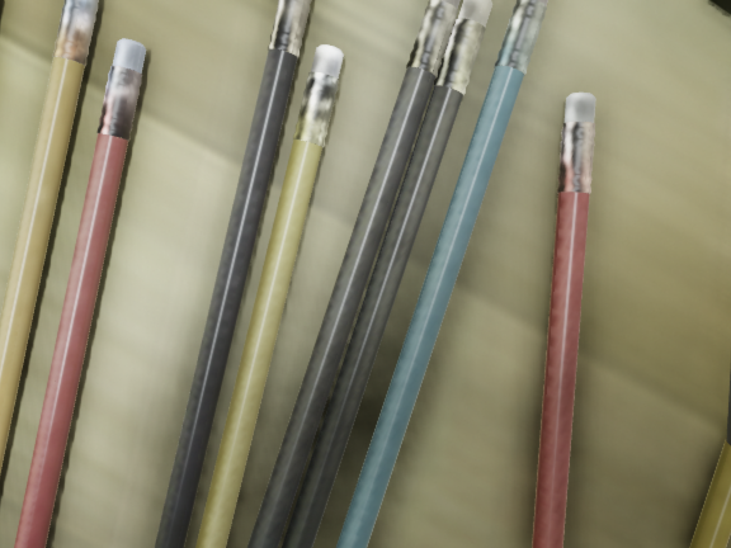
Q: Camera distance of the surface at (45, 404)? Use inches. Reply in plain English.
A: Approximately 6.6 in.
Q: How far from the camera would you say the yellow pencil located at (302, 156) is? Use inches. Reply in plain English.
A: The camera is 6.5 in from the yellow pencil located at (302, 156).
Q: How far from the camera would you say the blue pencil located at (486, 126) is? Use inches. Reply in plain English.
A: That's 6.4 in.
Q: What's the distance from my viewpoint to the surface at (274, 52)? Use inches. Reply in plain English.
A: Maybe 6.5 in.
